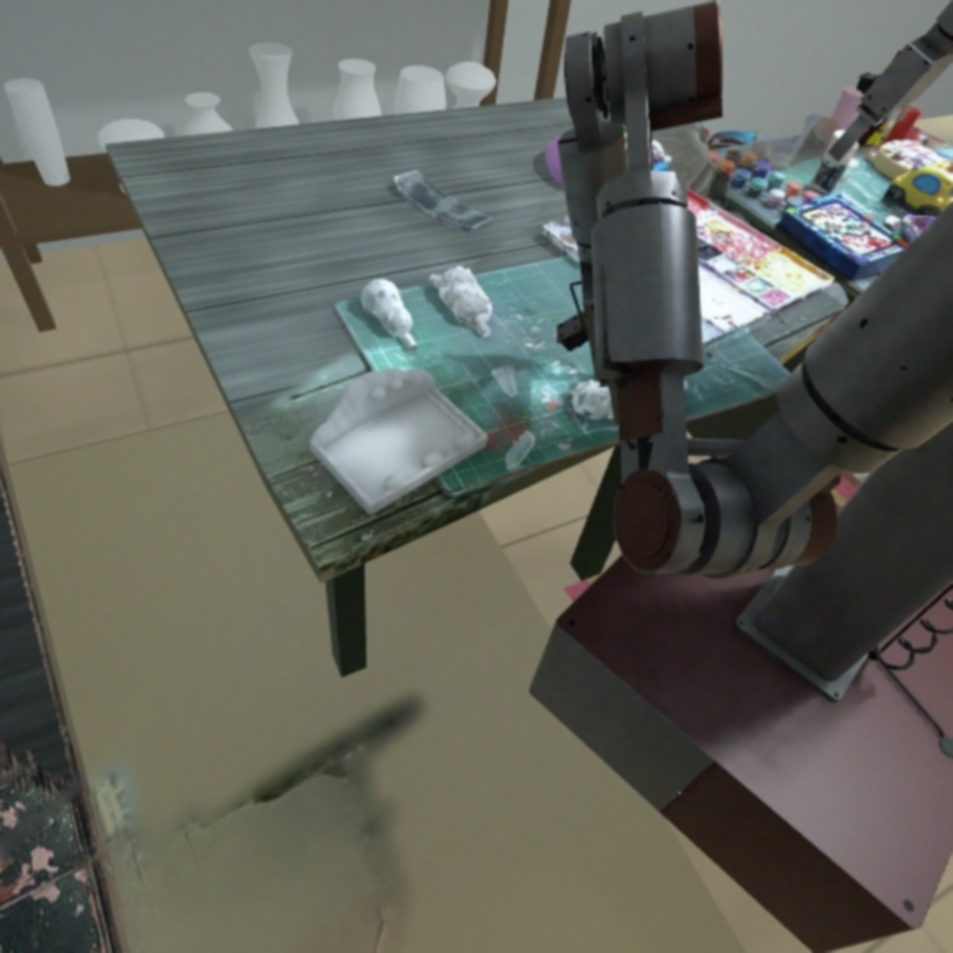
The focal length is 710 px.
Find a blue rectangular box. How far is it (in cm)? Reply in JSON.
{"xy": [850, 240], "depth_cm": 128.7}
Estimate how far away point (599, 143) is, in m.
0.53
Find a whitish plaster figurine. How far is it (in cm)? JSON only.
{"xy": [463, 304], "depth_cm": 80.2}
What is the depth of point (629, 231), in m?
0.47
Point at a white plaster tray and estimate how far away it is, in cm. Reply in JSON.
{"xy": [373, 463], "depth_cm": 65.4}
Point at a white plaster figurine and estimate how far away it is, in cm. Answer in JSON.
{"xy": [383, 301], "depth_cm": 78.7}
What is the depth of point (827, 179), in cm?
141.6
